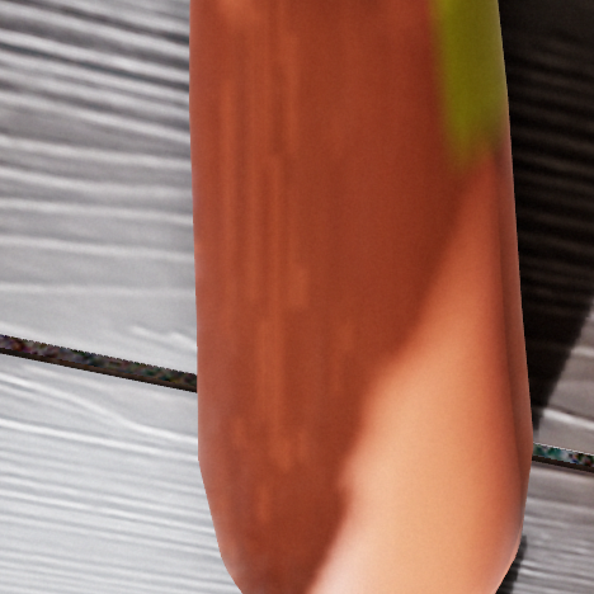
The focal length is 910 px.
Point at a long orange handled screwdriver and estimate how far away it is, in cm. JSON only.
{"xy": [408, 193], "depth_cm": 5.8}
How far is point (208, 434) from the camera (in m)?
0.075
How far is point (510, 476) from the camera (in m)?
0.077
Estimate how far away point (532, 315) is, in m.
0.096
